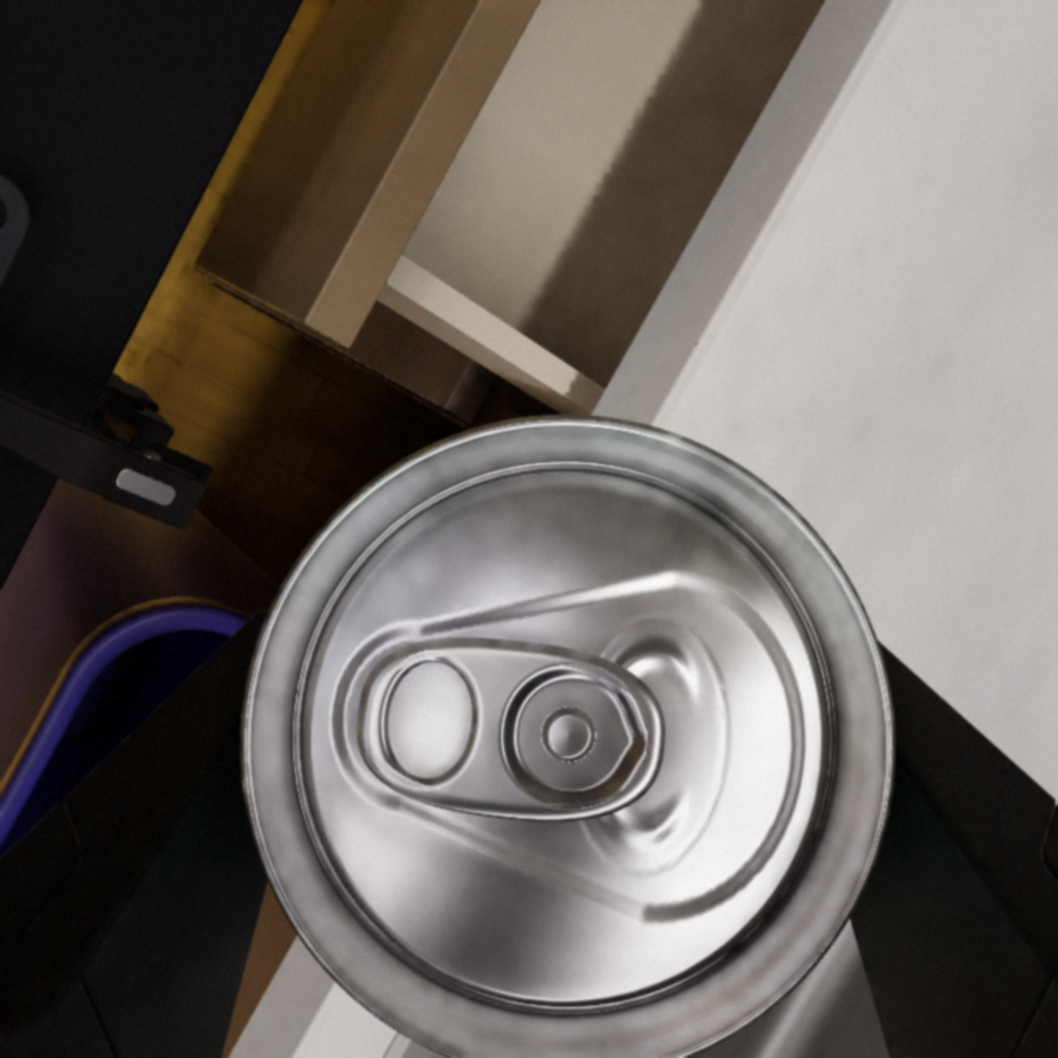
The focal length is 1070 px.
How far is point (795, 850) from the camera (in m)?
0.090
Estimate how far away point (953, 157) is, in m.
0.418
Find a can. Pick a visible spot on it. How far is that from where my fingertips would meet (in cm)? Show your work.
Where the fingertips would meet: at (532, 646), depth ≈ 12.4 cm
Can: at (500, 803), depth ≈ 8.7 cm
Forward = object depth - fingertip depth = 8.7 - 12.4 = -3.7 cm
Right of the fingertips ≈ -0.3 cm
Down from the fingertips ≈ 0.9 cm
Straight-line distance = √(forward² + right² + down²) = √((-3.7)² + (-0.3)² + 0.9²) = 3.8 cm
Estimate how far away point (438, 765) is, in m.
0.089
